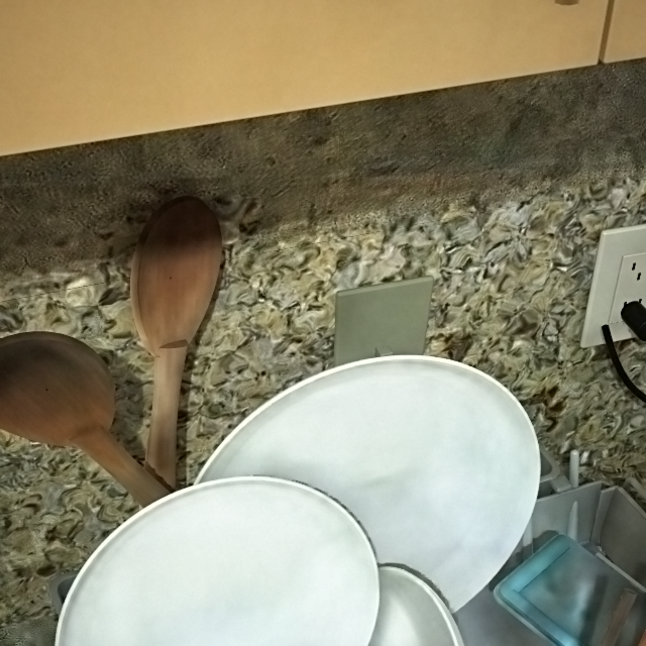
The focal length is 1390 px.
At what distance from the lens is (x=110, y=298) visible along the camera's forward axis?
90.3cm

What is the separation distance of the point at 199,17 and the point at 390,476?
49.9 cm

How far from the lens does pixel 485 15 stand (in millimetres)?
513

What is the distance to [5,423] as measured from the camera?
799mm

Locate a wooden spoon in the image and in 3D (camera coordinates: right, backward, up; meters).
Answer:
[44,408], at (-0.161, -0.804, -0.049)

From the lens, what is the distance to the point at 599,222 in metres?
1.026

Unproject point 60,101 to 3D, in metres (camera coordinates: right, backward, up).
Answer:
(-0.089, -0.470, 0.075)

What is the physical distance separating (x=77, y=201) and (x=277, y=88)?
1.238 feet

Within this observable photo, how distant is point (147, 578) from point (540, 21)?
1.521ft

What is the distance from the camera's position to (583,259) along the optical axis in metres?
1.043

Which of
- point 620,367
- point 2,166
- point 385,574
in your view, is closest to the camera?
point 2,166

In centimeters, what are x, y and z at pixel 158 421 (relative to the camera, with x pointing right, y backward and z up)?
(-10.8, -91.2, -6.5)

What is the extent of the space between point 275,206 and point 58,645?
1.007 ft

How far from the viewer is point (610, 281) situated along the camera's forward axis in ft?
3.465

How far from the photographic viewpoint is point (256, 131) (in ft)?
2.851

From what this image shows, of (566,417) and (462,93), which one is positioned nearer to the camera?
(462,93)

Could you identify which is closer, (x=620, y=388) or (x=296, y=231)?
(x=296, y=231)

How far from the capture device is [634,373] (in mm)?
1144
